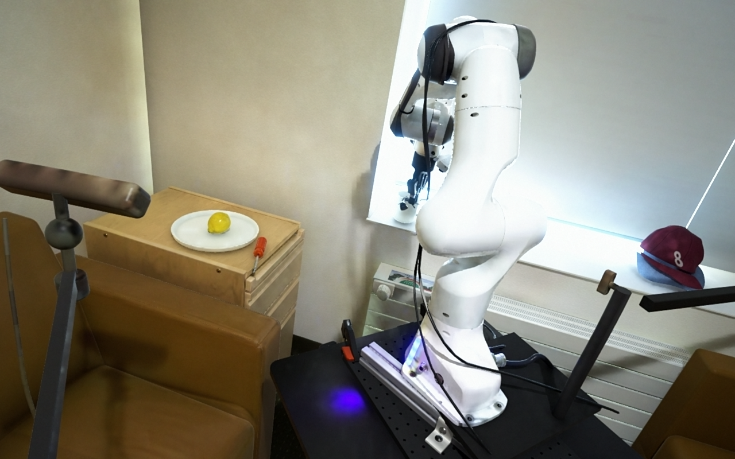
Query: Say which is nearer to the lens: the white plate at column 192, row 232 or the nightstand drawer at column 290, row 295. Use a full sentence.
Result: Between the white plate at column 192, row 232 and the nightstand drawer at column 290, row 295, the one that comes first in depth is the white plate.
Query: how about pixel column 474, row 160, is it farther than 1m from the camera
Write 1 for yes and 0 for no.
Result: 0
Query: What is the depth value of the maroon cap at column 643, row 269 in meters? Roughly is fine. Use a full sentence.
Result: The maroon cap at column 643, row 269 is at a depth of 1.4m.
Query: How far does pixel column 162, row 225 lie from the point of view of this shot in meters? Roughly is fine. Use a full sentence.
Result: From where the picture was taken, pixel column 162, row 225 is about 1.3m away.
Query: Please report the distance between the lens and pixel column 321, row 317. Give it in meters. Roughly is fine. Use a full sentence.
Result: Pixel column 321, row 317 appears at a camera distance of 1.8m.
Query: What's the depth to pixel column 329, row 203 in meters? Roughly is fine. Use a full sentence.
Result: Measured from the camera, pixel column 329, row 203 is 1.6m away.
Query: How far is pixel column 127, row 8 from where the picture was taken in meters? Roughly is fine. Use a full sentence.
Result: Along the camera's viewing axis, pixel column 127, row 8 is 1.4m out.
